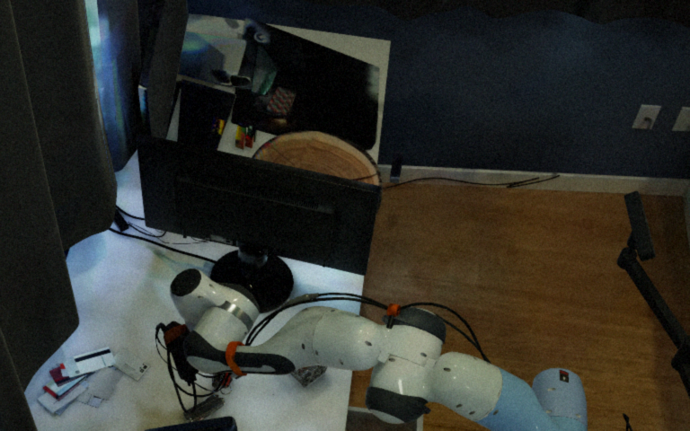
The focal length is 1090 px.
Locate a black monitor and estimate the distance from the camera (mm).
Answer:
(172, 204), 2604 mm

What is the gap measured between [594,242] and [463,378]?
2072 millimetres

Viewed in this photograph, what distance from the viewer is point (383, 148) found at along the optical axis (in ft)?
12.660

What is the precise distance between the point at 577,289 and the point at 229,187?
168.2 centimetres

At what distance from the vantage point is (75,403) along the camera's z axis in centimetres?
251.1

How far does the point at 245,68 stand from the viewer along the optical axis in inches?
127.47

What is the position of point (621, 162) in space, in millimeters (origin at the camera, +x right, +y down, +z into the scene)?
(993, -192, 3926)

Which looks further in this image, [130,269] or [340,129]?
[340,129]

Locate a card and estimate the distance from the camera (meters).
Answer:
[49,389], 2.518 meters

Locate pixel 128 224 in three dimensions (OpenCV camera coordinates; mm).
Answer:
(-560, 24, 2821)

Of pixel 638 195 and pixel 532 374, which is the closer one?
pixel 638 195

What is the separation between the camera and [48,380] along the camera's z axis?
100.09 inches

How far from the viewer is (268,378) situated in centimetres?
259.5

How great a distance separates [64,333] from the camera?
2434mm

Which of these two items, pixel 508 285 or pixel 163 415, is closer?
pixel 163 415

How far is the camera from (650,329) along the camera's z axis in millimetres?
3674

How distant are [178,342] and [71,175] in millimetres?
463

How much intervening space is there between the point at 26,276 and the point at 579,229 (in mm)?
2285

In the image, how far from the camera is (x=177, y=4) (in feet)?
9.968
